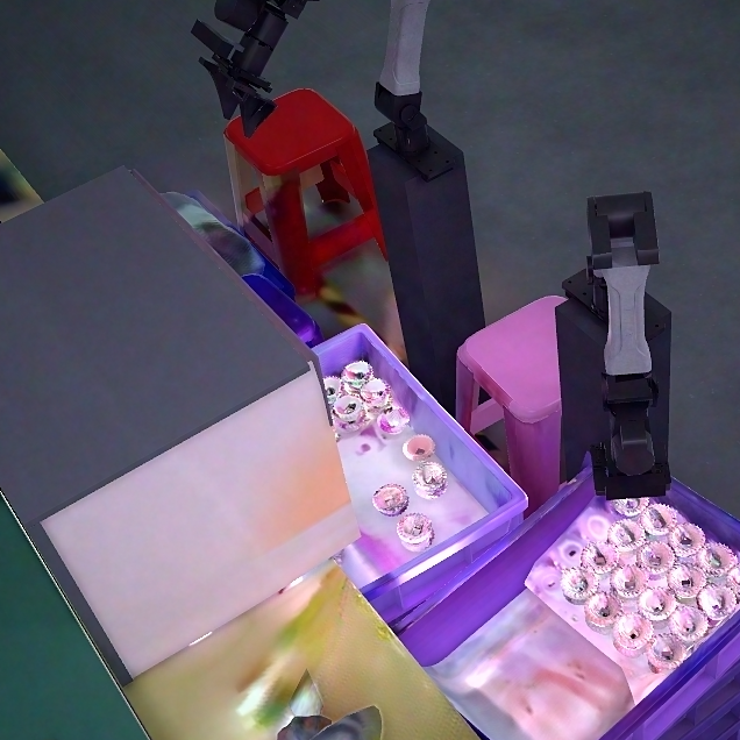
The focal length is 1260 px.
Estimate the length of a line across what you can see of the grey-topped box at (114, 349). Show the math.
Real size ≈ 67.1 cm
Edge pixels: (29, 209), (266, 598)
Apparent size = √((266 − 29)² + (598 − 209)²) = 456 px
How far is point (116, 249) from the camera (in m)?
1.794
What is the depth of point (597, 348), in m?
2.106
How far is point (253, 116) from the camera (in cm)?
218.7
